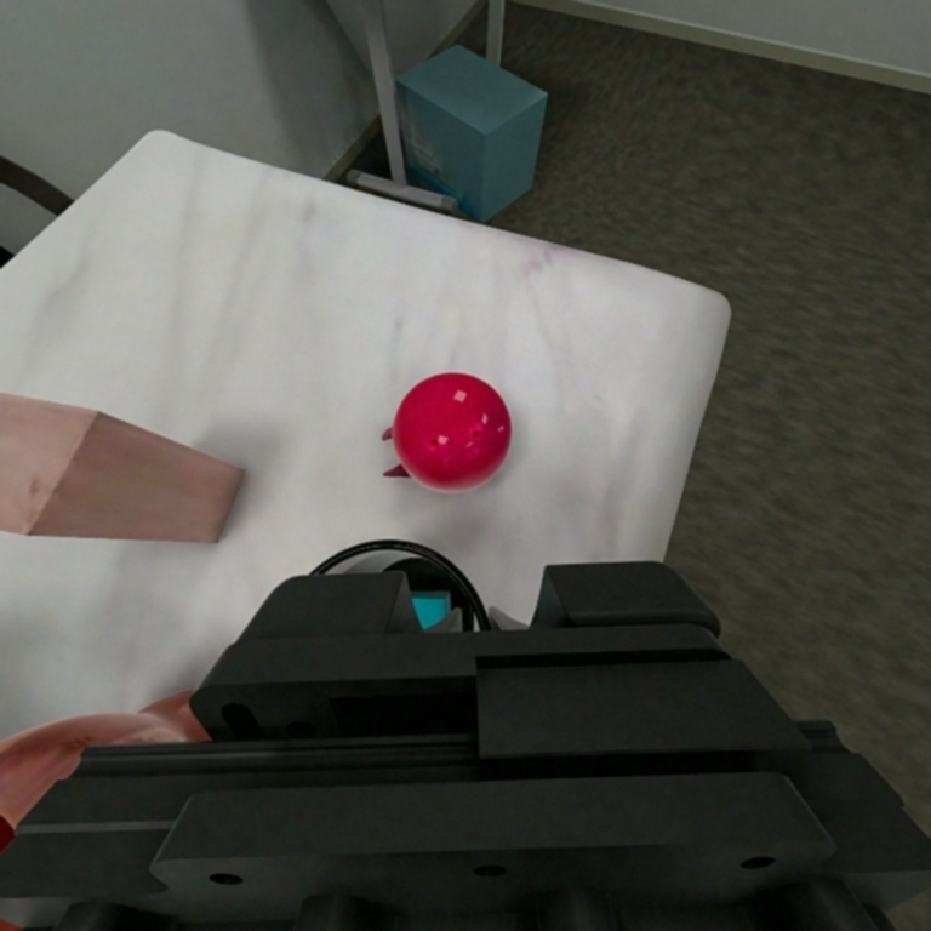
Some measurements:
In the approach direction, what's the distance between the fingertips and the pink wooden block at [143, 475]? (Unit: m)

approximately 0.050 m

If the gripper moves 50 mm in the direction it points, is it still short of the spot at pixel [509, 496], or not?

yes

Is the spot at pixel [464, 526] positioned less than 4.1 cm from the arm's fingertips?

no

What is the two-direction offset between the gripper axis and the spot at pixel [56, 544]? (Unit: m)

left 0.309 m / down 0.021 m

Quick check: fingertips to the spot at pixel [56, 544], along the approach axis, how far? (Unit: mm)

approximately 81 mm

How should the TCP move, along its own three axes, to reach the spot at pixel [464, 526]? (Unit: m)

left 0.004 m / down 0.011 m / forward 0.086 m

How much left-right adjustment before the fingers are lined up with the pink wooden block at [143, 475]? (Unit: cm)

left 18.4 cm

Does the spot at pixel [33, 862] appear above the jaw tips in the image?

no

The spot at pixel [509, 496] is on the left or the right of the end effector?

right

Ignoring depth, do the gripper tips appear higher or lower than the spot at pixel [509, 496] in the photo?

lower

